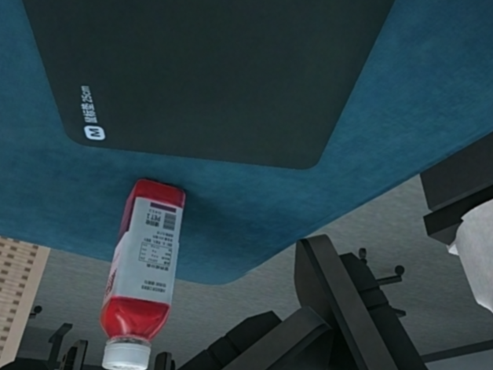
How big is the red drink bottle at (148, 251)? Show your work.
Physical size ≈ 16.3 cm
Opposite edges: (127, 343), (164, 184)
Size in the image = sqrt((164 - 127)^2 + (343 - 184)^2) = 163 px
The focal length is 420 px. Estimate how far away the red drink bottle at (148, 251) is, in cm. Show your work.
Depth = focal length * physical size / size in the image = 420 * 16.3 / 163 = 42.0 cm
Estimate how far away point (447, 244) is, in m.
0.535
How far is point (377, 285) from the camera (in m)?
0.091
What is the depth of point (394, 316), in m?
0.085
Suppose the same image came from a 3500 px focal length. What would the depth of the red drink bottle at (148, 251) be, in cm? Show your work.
Depth = focal length * physical size / size in the image = 3500 * 16.3 / 163 = 350.0 cm
